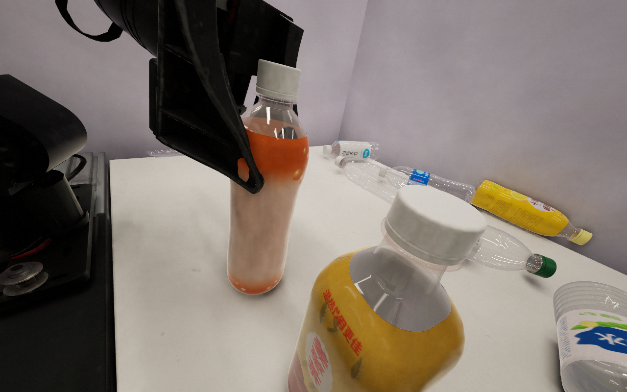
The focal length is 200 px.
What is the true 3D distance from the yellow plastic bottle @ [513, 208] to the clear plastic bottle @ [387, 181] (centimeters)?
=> 30.7 centimeters.
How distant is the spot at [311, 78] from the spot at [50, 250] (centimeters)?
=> 70.8 centimeters.
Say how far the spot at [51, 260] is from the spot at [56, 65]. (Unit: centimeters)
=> 38.8 centimeters.
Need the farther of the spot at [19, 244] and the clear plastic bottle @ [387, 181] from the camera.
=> The clear plastic bottle @ [387, 181].
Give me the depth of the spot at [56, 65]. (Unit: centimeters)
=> 35.9 centimeters.
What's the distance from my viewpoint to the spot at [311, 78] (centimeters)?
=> 68.6 centimeters.
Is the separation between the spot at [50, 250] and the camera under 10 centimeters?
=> No.
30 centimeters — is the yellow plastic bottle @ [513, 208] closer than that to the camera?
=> No.
